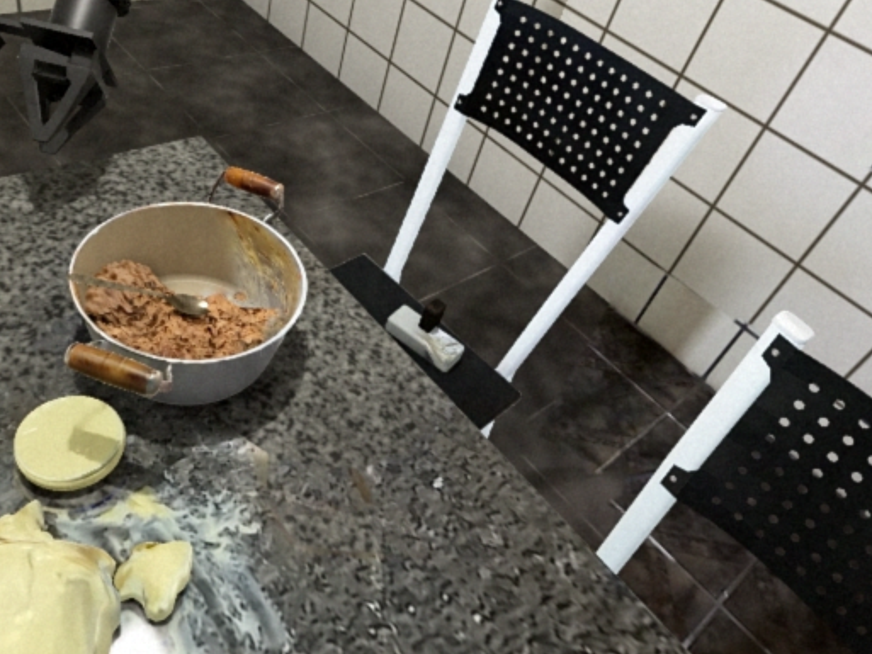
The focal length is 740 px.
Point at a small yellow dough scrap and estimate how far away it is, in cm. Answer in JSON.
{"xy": [152, 569], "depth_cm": 49.3}
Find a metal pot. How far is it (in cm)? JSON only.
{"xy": [249, 267], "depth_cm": 69.8}
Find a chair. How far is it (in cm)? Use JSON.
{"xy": [485, 394], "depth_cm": 110.6}
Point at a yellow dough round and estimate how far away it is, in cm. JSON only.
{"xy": [56, 445], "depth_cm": 54.1}
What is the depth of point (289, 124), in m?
2.239
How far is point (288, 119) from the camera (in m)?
2.258
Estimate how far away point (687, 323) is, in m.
1.808
